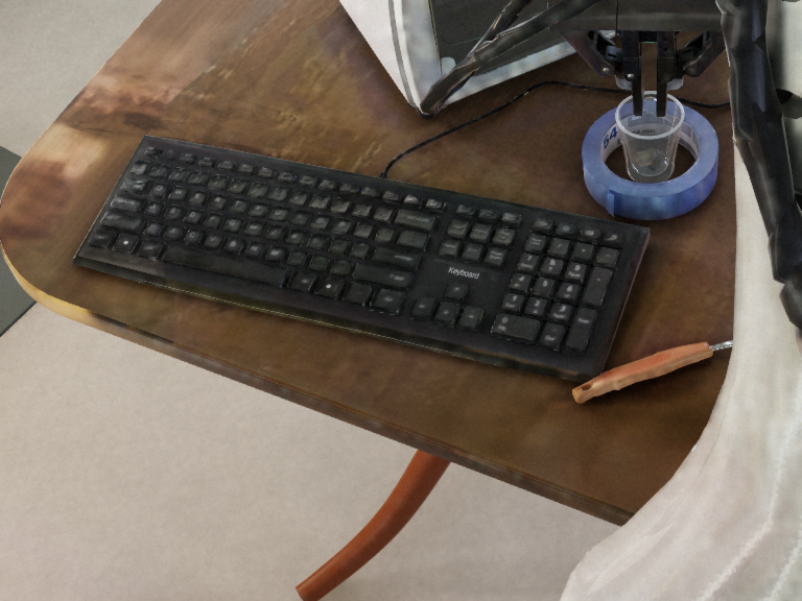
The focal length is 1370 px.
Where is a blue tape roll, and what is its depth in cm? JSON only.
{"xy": [689, 189], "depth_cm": 105.0}
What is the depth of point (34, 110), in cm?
244.9
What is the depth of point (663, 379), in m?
0.975
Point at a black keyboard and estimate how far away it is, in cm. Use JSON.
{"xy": [573, 297], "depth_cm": 100.9}
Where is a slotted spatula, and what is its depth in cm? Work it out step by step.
Position in the image: (607, 384)
Edge pixels: (573, 395), (708, 345)
Apparent size = sqrt((708 - 573)**2 + (395 - 345)**2) = 144 px
Physical size ~ 10.3 cm
Distance = focal length * physical size / apparent size = 1370 * 10.3 / 144 = 98.0 cm
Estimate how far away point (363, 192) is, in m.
1.105
